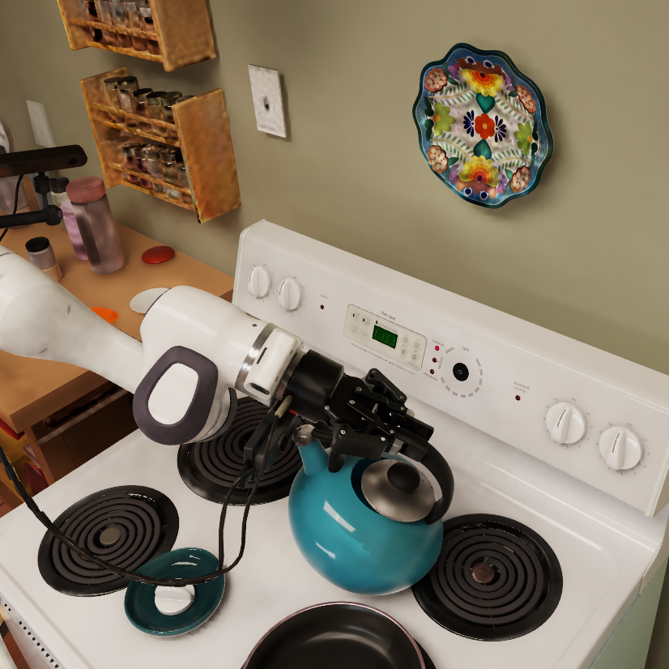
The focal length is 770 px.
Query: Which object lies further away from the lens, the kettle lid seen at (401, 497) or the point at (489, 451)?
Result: The point at (489, 451).
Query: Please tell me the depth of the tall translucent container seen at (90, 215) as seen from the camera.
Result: 64.5 inches.
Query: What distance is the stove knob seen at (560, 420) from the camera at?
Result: 36.3 inches.
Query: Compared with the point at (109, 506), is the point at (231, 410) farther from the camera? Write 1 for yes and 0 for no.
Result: 0
